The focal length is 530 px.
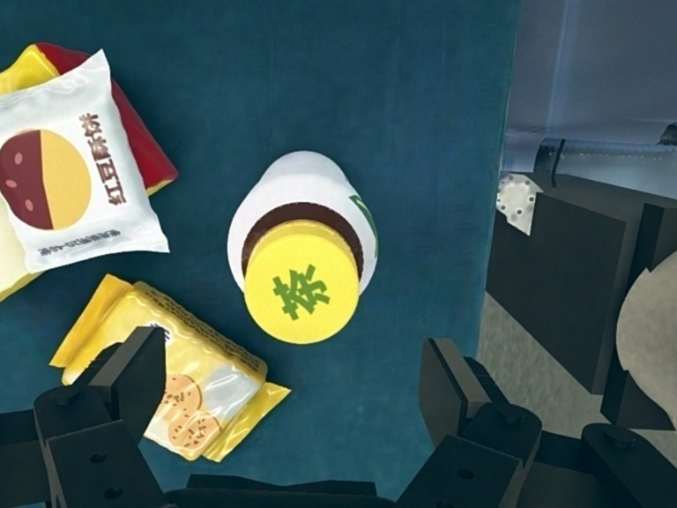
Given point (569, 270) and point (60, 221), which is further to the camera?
point (569, 270)

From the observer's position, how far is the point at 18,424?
10.2cm

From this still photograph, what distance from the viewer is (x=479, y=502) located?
0.077m

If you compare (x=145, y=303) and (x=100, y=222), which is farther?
(x=145, y=303)

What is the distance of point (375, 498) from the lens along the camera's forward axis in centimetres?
8.5

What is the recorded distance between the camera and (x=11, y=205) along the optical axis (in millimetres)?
270

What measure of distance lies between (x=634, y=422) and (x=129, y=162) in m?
0.407

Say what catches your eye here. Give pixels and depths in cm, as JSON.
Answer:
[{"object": "bread snack", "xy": [78, 214], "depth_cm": 27.2}]

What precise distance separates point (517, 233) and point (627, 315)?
0.695 feet

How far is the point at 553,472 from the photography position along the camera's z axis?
0.340ft

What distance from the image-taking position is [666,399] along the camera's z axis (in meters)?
0.391

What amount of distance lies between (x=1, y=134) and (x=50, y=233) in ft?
0.181

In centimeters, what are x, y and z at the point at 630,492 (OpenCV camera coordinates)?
(4.7, 3.9, 9.0)

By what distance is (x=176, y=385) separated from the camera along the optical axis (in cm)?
38.0

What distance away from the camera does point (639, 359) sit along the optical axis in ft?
1.291

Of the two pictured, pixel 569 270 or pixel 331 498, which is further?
pixel 569 270

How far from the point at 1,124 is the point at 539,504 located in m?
0.290

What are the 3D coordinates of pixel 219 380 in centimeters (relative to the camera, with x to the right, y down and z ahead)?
(-8.7, 9.2, 38.2)
